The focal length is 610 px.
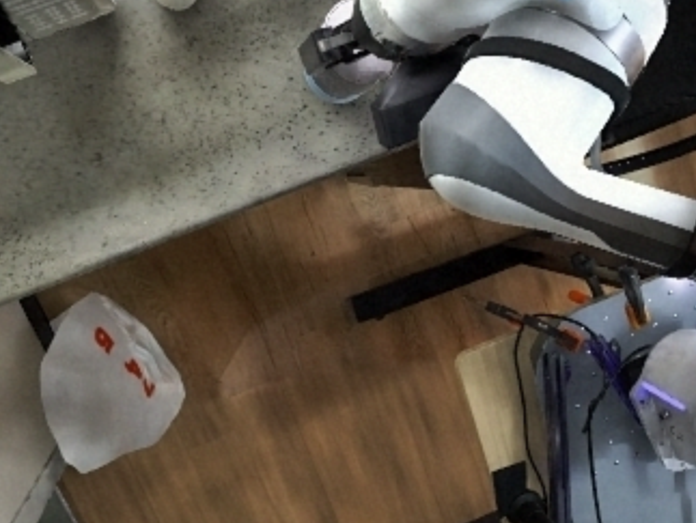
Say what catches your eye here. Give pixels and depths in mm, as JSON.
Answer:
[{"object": "white plastic bag", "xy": [104, 356], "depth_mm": 1323}]

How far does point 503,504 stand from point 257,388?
0.893 meters

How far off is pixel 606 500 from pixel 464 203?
0.819 m

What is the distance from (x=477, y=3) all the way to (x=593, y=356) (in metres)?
0.730

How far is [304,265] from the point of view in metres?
1.669

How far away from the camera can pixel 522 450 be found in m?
0.946

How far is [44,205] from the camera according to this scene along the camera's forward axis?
0.711 metres

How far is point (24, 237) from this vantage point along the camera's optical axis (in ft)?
2.333

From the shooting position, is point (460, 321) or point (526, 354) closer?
point (526, 354)

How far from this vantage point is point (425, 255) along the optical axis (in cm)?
173.9

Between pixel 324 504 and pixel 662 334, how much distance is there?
3.798ft

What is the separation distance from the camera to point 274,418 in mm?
1709

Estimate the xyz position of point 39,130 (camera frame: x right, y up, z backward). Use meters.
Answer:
(-0.354, 0.150, -0.699)

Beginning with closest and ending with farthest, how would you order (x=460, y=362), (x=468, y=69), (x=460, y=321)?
(x=468, y=69), (x=460, y=362), (x=460, y=321)

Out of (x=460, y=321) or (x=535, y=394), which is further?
(x=460, y=321)

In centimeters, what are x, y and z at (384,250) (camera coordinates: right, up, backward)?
(10.6, 2.8, -171.2)

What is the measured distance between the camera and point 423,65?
474mm

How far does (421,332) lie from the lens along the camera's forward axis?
176.8 cm
